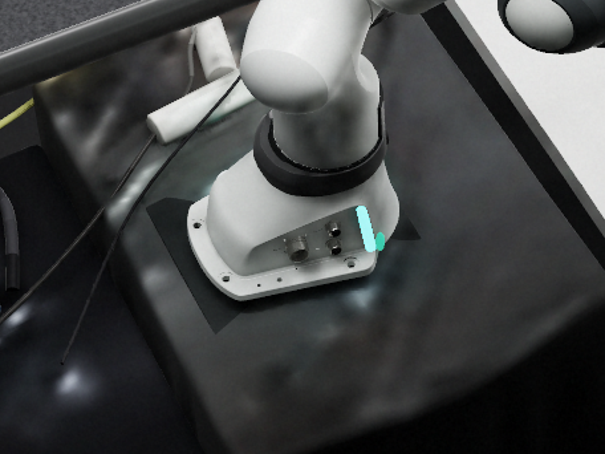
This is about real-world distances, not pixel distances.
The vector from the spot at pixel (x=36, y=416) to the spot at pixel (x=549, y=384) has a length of 54 cm.
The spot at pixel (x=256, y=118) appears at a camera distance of 448 cm.
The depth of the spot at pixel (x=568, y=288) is 431 cm.
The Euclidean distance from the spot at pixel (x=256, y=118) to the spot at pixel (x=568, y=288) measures 41 cm.
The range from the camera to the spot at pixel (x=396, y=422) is 423 cm.
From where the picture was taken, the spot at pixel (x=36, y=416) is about 433 cm away.
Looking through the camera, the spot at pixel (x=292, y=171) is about 423 cm away.
